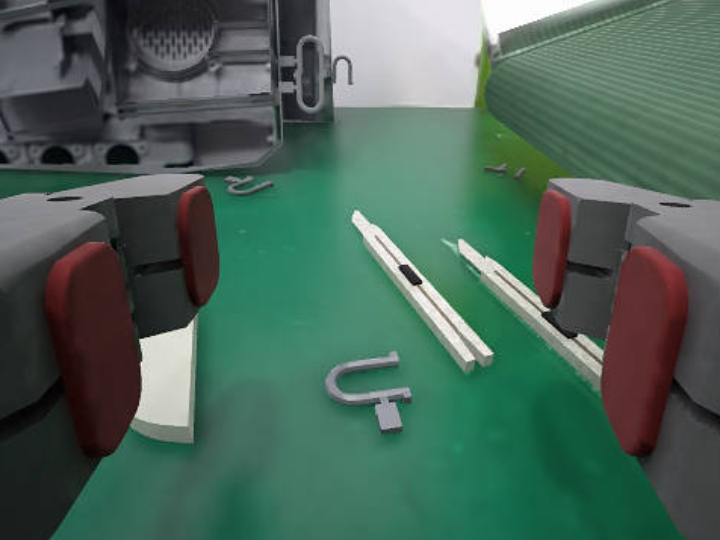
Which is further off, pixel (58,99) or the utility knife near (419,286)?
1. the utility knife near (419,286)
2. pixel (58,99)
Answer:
2.
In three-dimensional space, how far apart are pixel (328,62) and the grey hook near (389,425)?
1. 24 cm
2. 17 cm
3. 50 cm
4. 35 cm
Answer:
3.
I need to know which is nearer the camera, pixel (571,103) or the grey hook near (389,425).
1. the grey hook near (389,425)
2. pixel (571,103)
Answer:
1.
